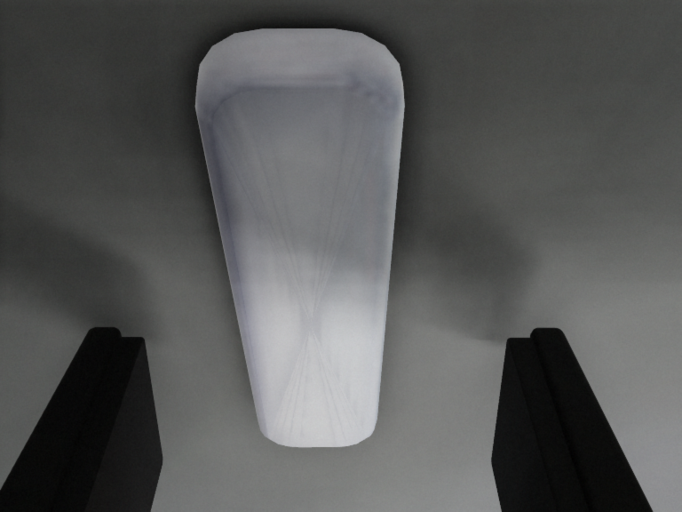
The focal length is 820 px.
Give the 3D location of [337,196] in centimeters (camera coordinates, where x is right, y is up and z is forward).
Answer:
(0.0, 0.6, 8.7)

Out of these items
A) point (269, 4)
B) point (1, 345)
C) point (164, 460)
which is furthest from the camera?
point (164, 460)

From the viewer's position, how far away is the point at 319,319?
0.107m

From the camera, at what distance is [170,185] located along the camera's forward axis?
9.7 cm

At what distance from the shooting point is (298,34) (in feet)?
0.248

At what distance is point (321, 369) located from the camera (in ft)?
0.390

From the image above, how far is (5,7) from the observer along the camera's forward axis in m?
0.076

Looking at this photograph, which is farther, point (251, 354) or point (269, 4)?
point (251, 354)

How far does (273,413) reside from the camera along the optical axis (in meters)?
0.131

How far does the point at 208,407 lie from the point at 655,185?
86mm

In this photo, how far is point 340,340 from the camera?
11.2cm

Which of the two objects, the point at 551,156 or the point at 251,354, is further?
the point at 251,354

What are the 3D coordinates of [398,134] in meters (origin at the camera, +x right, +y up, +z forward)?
(0.006, 0.012, 0.081)

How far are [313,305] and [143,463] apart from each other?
29mm

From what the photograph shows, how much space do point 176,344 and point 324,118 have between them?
0.204ft

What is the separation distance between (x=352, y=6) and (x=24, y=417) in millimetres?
108

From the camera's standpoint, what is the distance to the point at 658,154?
0.093m
